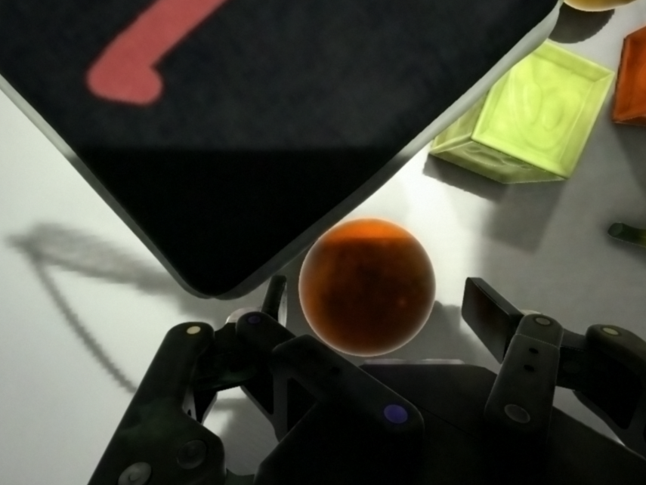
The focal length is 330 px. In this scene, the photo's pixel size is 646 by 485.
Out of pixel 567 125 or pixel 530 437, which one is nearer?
pixel 530 437

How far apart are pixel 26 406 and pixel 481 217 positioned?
0.317 metres

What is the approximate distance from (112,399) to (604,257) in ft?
1.104

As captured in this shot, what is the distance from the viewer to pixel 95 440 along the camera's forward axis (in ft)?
0.731

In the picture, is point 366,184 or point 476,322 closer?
point 366,184

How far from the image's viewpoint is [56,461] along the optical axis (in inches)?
8.80

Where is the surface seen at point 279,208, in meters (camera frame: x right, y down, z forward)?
(-0.006, -0.005, 0.048)

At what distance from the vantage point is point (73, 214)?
0.201 metres

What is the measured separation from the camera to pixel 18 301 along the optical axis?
0.681 ft

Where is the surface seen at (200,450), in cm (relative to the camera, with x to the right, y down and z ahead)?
(-2.3, 4.0, 6.5)

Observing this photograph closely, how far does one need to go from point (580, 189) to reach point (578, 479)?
0.673 feet

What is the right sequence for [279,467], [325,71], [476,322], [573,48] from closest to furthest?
[325,71], [279,467], [476,322], [573,48]

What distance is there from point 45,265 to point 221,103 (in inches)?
8.90

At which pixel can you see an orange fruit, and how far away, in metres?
(385, 298), 0.143 metres

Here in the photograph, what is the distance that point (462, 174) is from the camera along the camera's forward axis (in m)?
0.208

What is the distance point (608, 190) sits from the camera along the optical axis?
0.700 ft

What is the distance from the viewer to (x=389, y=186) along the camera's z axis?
0.207 m

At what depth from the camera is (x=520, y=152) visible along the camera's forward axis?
154 mm
